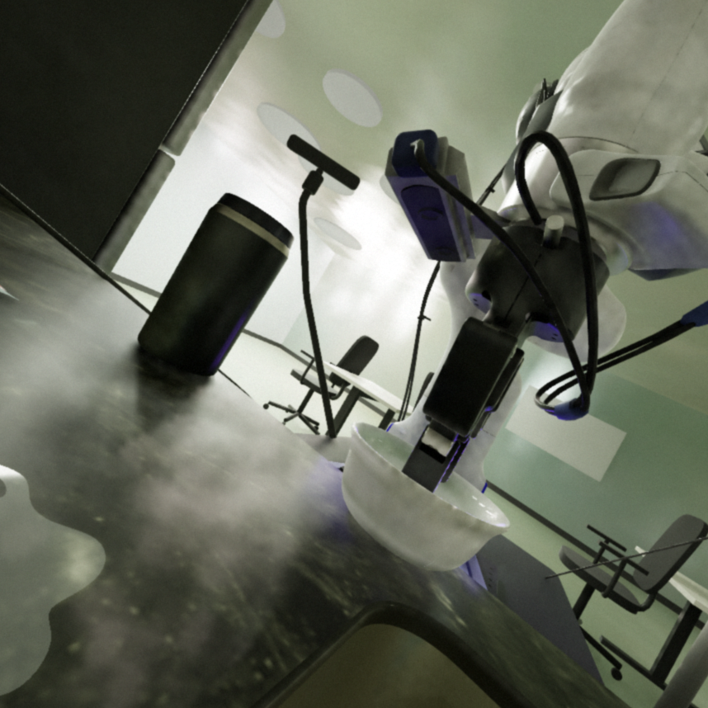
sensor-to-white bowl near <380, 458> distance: 21.9 cm
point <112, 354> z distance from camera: 28.9 cm
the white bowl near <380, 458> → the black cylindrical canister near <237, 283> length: 20.9 cm
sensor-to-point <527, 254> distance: 21.8 cm
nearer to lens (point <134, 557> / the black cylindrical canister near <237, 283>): point <134, 557>
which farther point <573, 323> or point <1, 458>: point <573, 323>
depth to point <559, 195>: 20.6 cm
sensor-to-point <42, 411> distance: 17.5 cm
